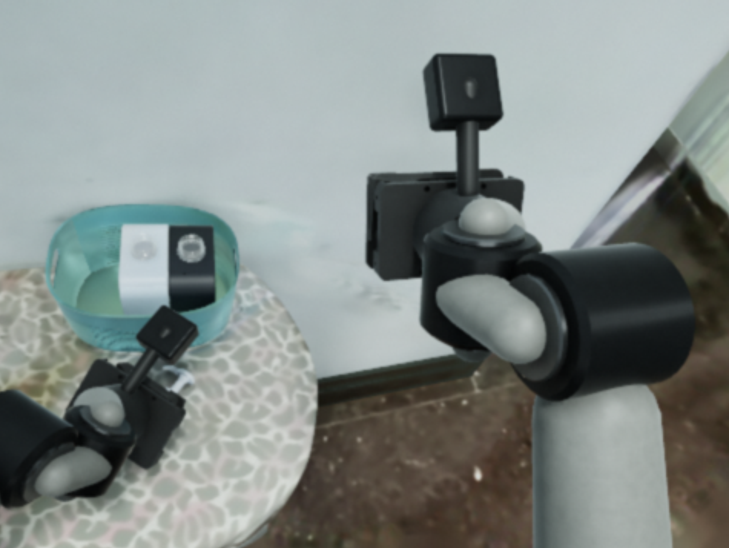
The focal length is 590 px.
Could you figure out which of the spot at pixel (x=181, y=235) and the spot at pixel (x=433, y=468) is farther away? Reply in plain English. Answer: For the spot at pixel (x=181, y=235) versus the spot at pixel (x=433, y=468), the deeper object is the spot at pixel (x=433, y=468).
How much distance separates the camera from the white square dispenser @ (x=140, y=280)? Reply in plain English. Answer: Relative to the camera, the white square dispenser @ (x=140, y=280) sits at a depth of 633mm.
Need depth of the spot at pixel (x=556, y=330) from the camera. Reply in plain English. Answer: Measured from the camera, the spot at pixel (x=556, y=330) is 231mm away.
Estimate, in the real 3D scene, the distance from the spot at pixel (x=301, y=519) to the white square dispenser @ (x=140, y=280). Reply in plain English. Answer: Between the spot at pixel (x=301, y=519) and the white square dispenser @ (x=140, y=280), the distance is 804mm.
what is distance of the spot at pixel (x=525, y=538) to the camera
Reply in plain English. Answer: The spot at pixel (x=525, y=538) is at a depth of 1303mm.
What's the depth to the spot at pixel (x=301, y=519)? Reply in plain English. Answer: As far as I can tell, the spot at pixel (x=301, y=519) is 1239mm from the camera.
